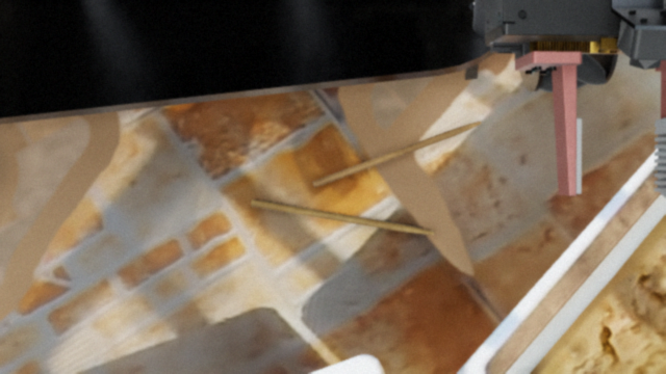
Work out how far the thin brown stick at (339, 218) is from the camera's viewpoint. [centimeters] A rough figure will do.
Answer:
Around 80 centimetres.
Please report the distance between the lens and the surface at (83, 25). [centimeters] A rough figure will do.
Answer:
Roughly 77 centimetres from the viewpoint.
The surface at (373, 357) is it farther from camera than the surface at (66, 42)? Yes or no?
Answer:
No.
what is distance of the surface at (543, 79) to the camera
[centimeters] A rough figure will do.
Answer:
Somewhere near 78 centimetres.
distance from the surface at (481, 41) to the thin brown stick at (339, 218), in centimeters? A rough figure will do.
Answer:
My estimate is 20 centimetres.
